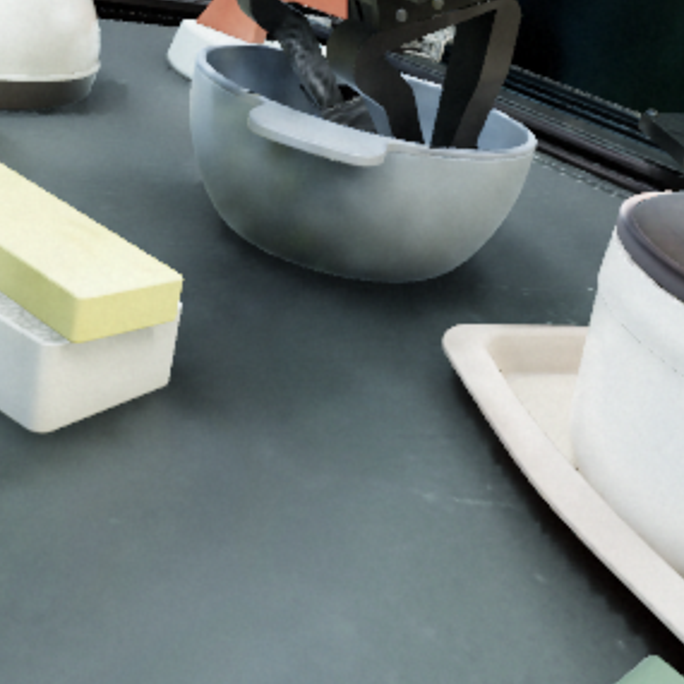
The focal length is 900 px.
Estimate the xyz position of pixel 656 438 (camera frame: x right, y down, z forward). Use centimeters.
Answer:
(6.1, 1.9, 16.9)

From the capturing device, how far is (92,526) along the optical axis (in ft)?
0.556

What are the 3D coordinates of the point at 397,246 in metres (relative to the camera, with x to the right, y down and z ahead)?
(0.018, -0.030, 0.277)

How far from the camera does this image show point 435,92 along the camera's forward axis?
356 millimetres

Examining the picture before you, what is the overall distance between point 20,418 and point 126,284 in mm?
35

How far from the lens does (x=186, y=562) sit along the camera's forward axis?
0.166 m

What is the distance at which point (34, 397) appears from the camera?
0.185 meters

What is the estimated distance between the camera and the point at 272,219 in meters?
0.279

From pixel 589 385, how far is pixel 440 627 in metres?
0.063

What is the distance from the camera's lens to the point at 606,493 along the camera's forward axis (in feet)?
0.609

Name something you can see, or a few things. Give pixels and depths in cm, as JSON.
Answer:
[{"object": "pale yellow block", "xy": [44, 250], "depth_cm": 18.8}]

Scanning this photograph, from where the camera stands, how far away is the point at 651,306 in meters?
0.167

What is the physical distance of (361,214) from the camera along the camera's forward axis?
268 mm
